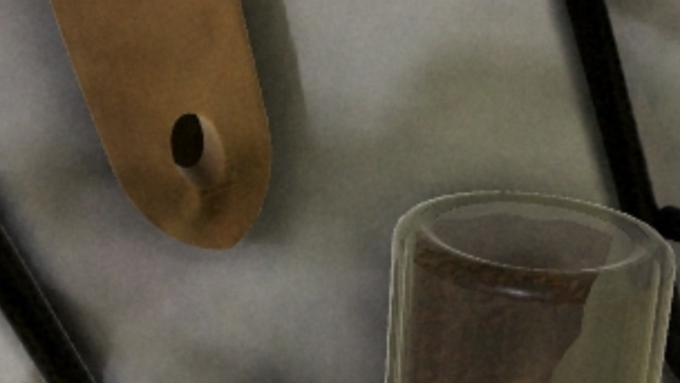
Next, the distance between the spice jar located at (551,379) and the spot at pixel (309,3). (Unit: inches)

2.6

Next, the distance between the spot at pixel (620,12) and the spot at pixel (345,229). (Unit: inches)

3.3

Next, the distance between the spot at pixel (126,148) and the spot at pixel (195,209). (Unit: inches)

0.5

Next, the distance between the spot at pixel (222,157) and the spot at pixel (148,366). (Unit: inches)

1.7

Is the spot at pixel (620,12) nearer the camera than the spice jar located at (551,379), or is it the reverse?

spice jar located at (551,379)

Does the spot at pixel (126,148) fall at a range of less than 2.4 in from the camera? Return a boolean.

False

